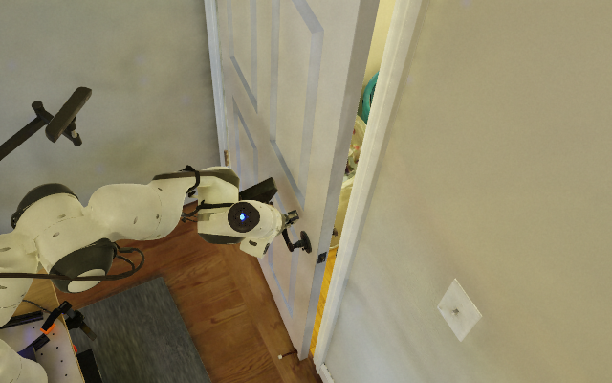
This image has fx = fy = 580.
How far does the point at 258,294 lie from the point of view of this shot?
2.49 meters
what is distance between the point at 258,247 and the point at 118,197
0.45 meters
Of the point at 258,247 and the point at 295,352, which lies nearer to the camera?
the point at 258,247
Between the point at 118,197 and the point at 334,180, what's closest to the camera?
the point at 118,197
